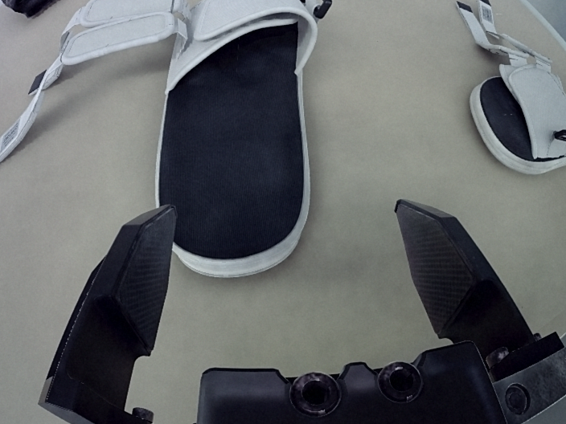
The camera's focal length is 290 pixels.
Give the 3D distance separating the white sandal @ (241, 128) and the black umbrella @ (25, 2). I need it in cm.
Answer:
~41.4 cm
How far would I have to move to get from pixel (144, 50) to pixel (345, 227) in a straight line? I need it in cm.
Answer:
Approximately 22.4 cm.
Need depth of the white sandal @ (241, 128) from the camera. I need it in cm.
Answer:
About 15.4 cm.
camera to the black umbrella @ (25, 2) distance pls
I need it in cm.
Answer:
That's 21.0 cm.
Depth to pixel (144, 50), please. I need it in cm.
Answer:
Looks like 21.0 cm.
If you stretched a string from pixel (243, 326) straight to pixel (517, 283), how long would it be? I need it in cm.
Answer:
My estimate is 19.4 cm.
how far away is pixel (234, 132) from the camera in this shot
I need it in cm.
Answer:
15.3 cm or so.
